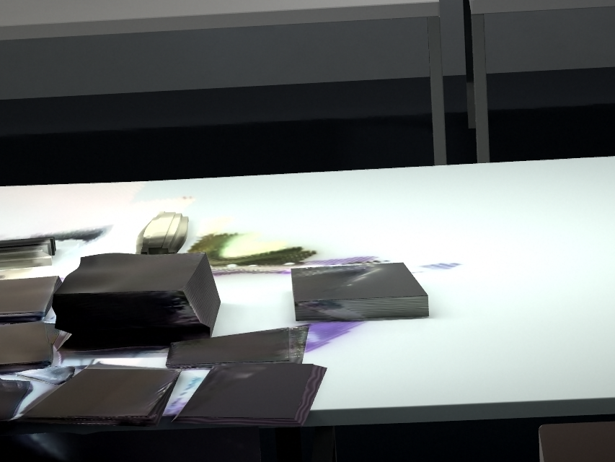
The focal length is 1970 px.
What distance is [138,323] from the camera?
341.6cm

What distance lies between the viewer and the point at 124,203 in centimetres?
428.8

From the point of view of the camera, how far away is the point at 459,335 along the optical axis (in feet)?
11.079

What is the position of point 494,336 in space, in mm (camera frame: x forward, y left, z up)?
(3359, -318, -180)

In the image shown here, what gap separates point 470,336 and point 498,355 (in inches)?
4.23

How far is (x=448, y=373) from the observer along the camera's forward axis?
3.211 metres

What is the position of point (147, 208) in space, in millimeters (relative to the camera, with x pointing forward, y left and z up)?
(4239, 344, 47)

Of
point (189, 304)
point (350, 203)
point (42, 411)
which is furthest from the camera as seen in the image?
point (350, 203)

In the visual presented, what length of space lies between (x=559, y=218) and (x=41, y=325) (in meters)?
1.095

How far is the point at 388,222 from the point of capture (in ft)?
13.212

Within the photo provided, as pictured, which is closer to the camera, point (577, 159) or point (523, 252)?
point (523, 252)

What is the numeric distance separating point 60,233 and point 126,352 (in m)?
0.760

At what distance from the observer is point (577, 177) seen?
4.247m

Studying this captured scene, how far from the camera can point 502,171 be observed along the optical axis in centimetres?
433.5

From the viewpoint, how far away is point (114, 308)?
11.191 ft

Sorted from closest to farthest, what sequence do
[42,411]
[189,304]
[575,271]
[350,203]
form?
1. [42,411]
2. [189,304]
3. [575,271]
4. [350,203]

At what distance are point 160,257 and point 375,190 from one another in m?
0.807

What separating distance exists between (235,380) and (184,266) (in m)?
0.362

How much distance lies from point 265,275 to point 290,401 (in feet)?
2.172

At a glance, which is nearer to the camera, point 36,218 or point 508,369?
point 508,369

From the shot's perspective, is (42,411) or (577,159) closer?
(42,411)

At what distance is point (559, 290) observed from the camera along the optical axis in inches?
140.23

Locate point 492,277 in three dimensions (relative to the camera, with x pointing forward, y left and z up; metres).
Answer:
(3.655, -0.344, -0.086)
